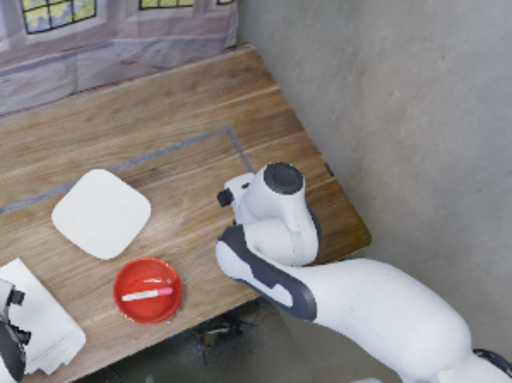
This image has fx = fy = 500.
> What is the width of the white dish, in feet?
Somewhere near 0.7 feet.
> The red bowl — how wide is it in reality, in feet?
Looks like 0.5 feet.
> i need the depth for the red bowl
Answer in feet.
It's about 4.1 feet away.
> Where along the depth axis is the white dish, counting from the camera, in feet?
4.3 feet from the camera.
